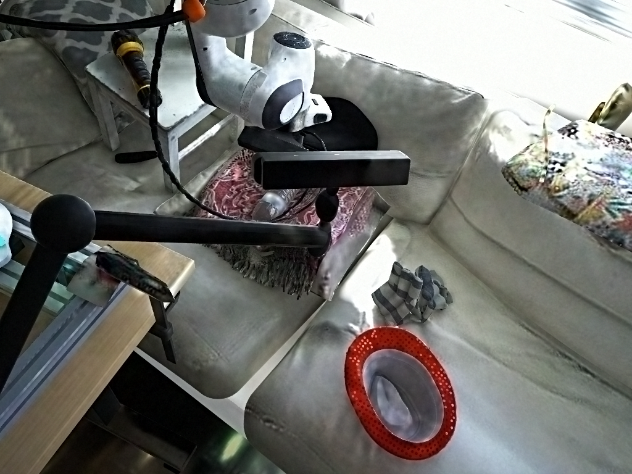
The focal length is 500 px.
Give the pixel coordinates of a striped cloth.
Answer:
(407, 289)

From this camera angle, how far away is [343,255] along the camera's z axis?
1.12 meters

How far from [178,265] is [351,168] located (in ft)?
1.27

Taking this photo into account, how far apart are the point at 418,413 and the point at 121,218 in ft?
2.57

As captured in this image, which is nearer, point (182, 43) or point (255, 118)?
point (255, 118)

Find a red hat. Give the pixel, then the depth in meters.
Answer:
[400, 419], 0.988 meters

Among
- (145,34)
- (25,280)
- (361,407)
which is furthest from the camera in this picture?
(145,34)

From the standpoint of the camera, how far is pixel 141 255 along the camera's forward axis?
2.596ft

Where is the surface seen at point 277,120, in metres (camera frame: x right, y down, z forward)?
(-0.066, -0.201, 0.856)

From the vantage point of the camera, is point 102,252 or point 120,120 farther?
point 120,120

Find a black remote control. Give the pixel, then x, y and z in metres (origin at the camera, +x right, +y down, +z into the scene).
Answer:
(149, 154), at (-0.468, -0.232, 1.403)

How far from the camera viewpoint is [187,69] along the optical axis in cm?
121.9

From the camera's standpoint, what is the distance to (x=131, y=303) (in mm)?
738

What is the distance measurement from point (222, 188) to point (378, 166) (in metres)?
0.75

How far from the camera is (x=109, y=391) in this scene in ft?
4.03

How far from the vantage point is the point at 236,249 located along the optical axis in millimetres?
1166

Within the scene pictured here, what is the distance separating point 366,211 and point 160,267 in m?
0.56

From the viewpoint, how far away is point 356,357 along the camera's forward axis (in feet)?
3.26

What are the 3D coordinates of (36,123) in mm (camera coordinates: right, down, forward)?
(-715, -291, 1275)

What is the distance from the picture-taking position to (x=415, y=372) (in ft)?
3.39
